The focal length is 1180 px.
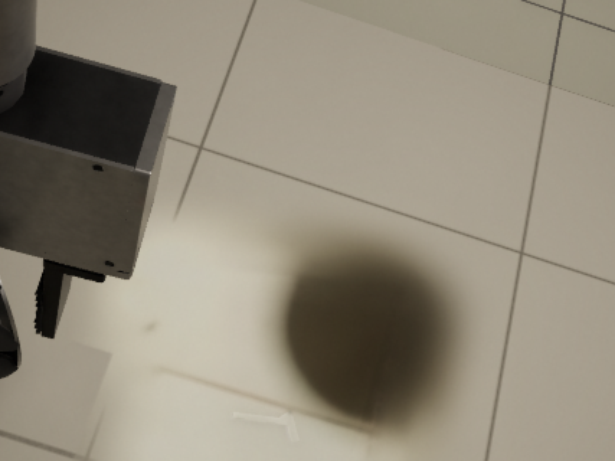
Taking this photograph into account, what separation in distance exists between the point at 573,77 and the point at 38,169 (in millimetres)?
1229

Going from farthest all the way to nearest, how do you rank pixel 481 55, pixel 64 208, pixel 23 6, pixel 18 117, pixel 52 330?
1. pixel 481 55
2. pixel 52 330
3. pixel 64 208
4. pixel 18 117
5. pixel 23 6

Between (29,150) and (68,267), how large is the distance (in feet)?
0.289

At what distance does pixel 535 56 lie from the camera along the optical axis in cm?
156.5

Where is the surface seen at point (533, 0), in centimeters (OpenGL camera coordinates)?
(31.0, 31.5, -161.7)

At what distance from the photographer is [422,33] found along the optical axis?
1545 mm

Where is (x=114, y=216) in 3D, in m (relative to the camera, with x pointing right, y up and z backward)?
(-0.074, 0.005, -0.453)

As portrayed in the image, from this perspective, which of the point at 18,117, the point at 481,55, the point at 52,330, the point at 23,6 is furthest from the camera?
the point at 481,55

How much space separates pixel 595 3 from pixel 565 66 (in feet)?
0.441

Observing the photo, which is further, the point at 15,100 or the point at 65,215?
the point at 65,215

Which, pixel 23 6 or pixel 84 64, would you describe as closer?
pixel 23 6

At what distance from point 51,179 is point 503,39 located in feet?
3.966

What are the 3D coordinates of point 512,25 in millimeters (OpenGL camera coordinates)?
(275, 276, -1586)

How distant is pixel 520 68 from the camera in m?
1.550

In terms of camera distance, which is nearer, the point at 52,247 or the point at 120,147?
the point at 120,147

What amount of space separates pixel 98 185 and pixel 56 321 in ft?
0.471

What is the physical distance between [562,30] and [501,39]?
0.308ft

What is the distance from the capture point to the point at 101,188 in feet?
1.435

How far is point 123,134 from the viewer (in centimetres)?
43.2

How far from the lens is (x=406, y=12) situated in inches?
61.33

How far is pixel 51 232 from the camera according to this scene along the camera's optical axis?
1.547 feet

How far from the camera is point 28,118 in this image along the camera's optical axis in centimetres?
42.6

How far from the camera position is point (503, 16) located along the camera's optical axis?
1.590 metres
